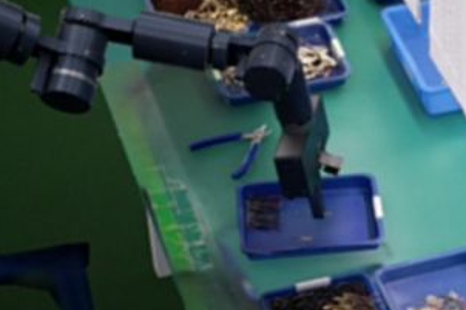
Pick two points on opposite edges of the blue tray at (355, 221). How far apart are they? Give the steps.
Actual span ≈ 21.8 cm
Edge pixels: (237, 222), (380, 210)
Span in pixels = sqrt((380 - 237)^2 + (222 - 210)^2) = 144 px
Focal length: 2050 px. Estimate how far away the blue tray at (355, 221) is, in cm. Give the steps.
Depth = focal length * actual span / span in pixels = 2050 * 21.8 / 144 = 310.3 cm
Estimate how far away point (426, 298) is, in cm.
298.6
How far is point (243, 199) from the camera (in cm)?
316.7
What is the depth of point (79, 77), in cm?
285.0
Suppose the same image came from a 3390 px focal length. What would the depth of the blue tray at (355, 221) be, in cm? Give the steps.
Depth = focal length * actual span / span in pixels = 3390 * 21.8 / 144 = 513.2 cm
